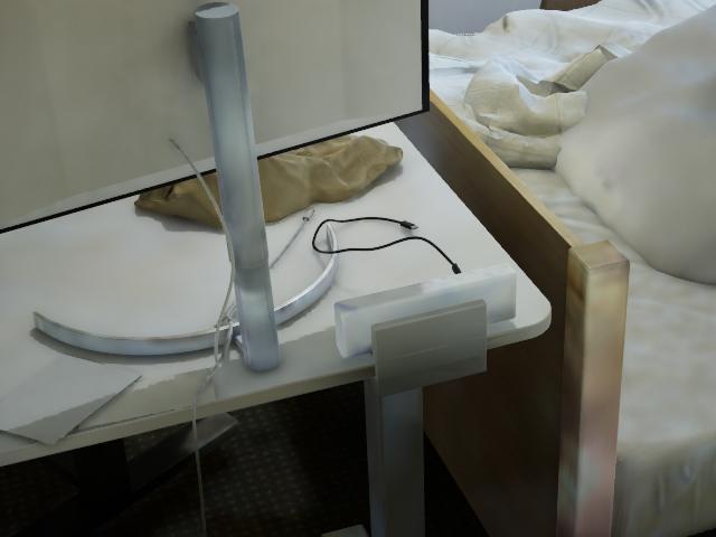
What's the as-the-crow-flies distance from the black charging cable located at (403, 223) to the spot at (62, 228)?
48 cm

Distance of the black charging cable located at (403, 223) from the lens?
178 cm

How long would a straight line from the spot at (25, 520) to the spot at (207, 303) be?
130 cm

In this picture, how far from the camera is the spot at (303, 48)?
147 cm

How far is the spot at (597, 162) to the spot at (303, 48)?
110 cm

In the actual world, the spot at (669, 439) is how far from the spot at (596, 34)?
138 cm

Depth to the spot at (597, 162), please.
244 cm

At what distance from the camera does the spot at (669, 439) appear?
191 cm

